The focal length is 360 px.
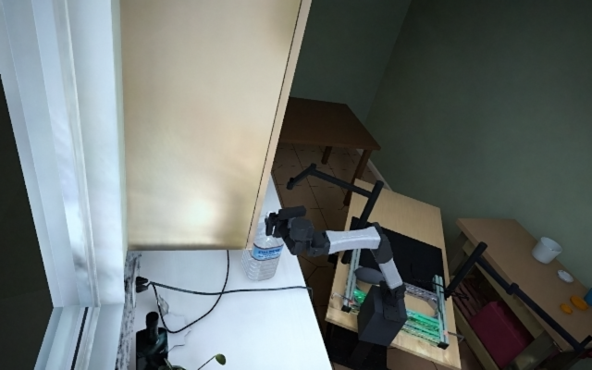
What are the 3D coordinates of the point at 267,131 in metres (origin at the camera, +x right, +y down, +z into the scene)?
(-0.061, -0.116, 0.790)

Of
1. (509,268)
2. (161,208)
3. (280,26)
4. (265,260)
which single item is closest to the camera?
(280,26)

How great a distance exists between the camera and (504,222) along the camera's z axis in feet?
8.189

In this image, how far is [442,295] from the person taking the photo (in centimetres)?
187.8

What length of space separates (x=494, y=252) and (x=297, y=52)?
2.017 metres

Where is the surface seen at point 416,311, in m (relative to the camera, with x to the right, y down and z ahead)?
(0.600, 0.628, 1.810)

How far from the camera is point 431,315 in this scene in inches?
71.24

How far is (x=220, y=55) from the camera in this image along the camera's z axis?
0.668m

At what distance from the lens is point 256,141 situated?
2.617 feet

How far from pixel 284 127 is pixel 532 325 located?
2.197 m

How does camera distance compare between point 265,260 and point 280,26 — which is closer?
point 280,26

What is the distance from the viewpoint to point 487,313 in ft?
7.283

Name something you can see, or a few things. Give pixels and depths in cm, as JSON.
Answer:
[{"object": "white tub", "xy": [548, 246], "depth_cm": 226.5}, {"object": "wall cupboard door", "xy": [302, 20], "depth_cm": 66.6}]

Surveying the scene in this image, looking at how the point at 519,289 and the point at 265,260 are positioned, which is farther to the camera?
the point at 519,289

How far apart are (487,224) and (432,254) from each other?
55.2cm

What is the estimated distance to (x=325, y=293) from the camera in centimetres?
271.3

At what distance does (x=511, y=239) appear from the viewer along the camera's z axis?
7.709 ft

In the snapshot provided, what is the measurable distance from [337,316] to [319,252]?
2.052ft
